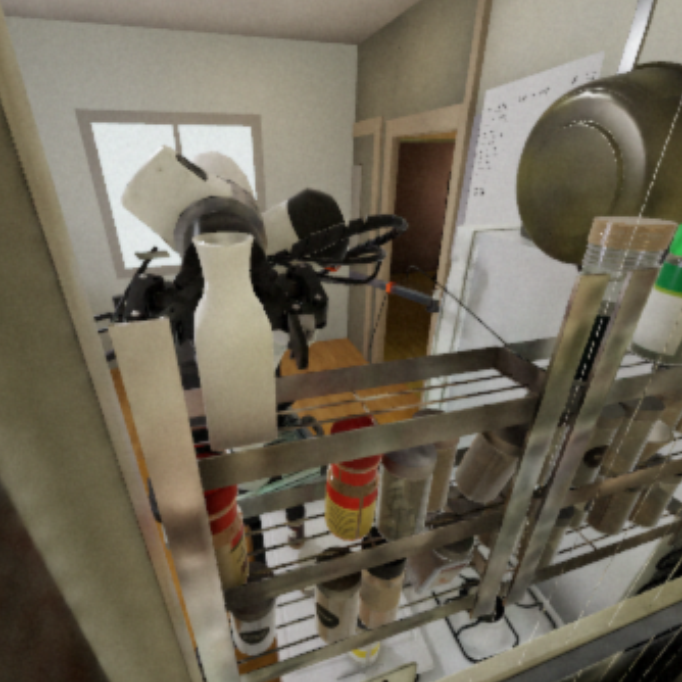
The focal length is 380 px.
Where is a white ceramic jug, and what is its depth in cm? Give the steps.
Location: (235, 354)
Endpoints: (228, 233), (238, 446)
Apparent span = √((238 − 228)² + (446 − 233)²) = 213 px
Actual span ≈ 13.8 cm
Depth = focal length × actual span ÷ apparent span = 380 × 13.8 ÷ 213 = 24.6 cm
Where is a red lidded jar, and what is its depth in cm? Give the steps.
Location: (342, 519)
Endpoints: (326, 497), (375, 501)
Apparent span = √((375 − 326)² + (501 − 497)²) = 49 px
Actual span ≈ 4.0 cm
Depth = focal length × actual span ÷ apparent span = 380 × 4.0 ÷ 49 = 31.0 cm
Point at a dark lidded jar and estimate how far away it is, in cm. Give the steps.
Location: (329, 617)
Endpoints: (314, 613), (357, 613)
Apparent span = 357 − 314 = 43 px
Actual span ≈ 4.1 cm
Depth = focal length × actual span ÷ apparent span = 380 × 4.1 ÷ 43 = 36.2 cm
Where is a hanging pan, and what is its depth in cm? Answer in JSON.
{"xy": [566, 145], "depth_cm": 50.3}
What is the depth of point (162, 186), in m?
0.319
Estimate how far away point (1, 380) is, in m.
0.155
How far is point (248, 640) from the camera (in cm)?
34.0
